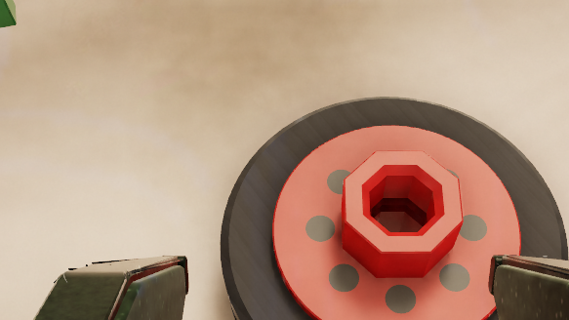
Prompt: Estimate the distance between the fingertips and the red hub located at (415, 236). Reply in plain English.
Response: The gap is 0.034 m.

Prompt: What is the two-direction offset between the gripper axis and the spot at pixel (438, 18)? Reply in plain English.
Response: Just 0.033 m to the right and 0.017 m up.

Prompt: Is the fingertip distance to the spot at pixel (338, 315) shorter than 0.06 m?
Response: Yes

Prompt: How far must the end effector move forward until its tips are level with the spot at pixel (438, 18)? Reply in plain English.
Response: Looks like 0.118 m.

